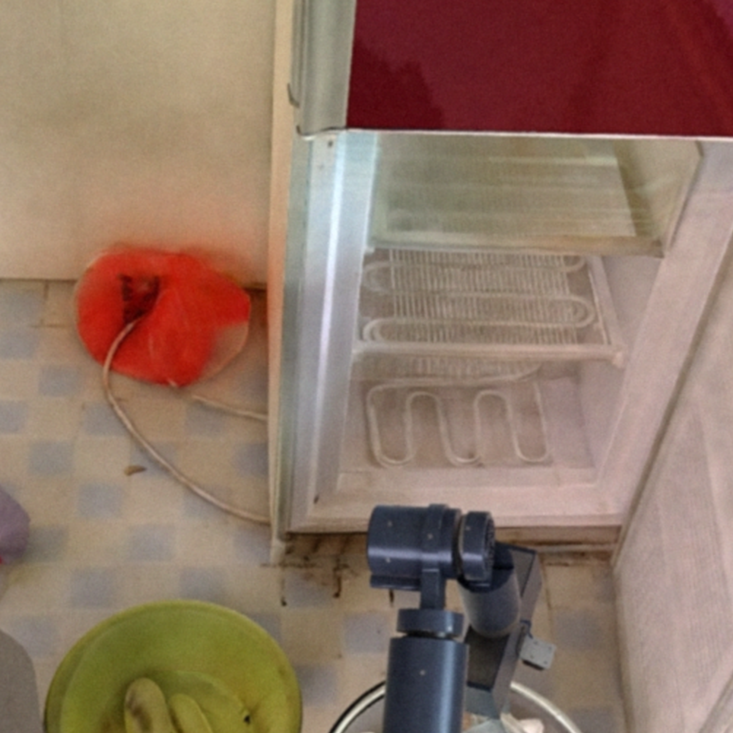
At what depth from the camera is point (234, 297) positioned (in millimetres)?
2280

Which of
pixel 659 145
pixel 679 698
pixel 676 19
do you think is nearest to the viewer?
pixel 676 19

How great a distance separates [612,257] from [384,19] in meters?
0.736

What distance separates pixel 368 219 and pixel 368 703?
538mm

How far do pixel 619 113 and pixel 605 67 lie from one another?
0.057 m

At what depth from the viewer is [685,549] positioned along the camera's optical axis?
1558mm

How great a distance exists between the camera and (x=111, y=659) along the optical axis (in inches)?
70.91

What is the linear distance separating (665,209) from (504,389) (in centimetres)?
50.9

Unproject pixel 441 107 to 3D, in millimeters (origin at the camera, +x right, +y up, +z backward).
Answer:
(70, 239, -1304)

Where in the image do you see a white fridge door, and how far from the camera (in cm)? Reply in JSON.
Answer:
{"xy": [720, 590], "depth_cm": 141.9}

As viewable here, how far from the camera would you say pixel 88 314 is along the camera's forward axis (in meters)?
2.226

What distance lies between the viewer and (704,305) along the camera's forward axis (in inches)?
62.68

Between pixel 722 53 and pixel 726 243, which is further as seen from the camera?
pixel 726 243

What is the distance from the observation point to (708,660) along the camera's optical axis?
1445 mm

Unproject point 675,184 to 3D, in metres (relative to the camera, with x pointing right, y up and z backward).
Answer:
(0.351, 0.207, -1.593)

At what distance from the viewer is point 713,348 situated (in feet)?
4.954

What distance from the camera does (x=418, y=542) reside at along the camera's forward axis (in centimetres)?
125.4

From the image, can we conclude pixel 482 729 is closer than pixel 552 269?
Yes

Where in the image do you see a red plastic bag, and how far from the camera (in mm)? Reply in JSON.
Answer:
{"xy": [186, 349], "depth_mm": 2188}
